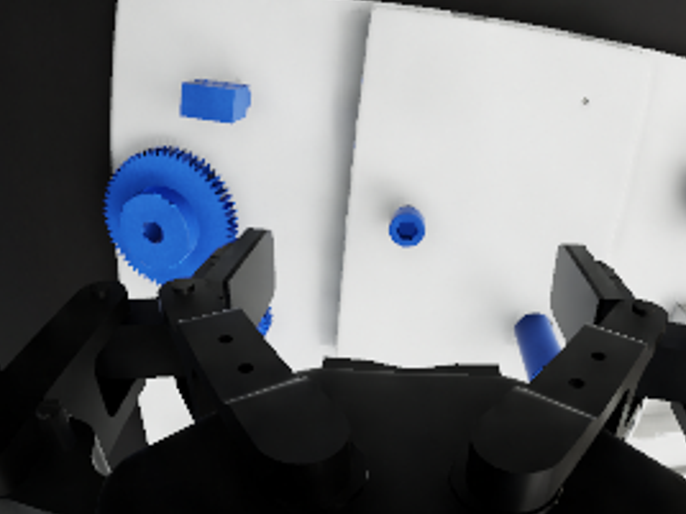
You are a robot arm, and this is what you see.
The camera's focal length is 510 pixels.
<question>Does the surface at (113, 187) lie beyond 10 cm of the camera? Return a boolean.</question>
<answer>true</answer>
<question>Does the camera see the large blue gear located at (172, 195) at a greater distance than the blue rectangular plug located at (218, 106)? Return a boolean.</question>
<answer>true</answer>
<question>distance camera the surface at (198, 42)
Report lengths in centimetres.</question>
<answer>18.9 cm</answer>
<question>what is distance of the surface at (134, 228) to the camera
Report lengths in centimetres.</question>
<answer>20.4 cm</answer>
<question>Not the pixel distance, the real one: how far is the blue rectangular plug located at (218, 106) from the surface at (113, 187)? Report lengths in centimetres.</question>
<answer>7.2 cm</answer>
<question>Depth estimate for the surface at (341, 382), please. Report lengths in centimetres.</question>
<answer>8.3 cm</answer>
